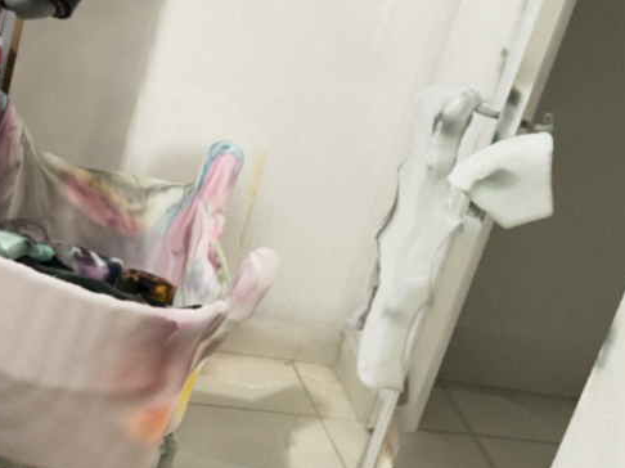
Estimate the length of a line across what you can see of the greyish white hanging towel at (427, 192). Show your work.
Actual size ≈ 60.8 cm
Edges: (367, 388), (461, 83)
Apparent size = √((461 − 367)² + (388 − 83)²) = 319 px
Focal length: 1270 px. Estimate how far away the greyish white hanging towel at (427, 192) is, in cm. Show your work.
Distance from the camera = focal length × actual size / apparent size = 1270 × 60.8 / 319 = 242.1 cm
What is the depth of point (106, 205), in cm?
257.2
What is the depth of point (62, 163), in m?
2.542
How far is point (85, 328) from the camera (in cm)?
191.1
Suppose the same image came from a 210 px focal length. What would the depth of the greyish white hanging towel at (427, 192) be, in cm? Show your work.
Distance from the camera = focal length × actual size / apparent size = 210 × 60.8 / 319 = 40.0 cm
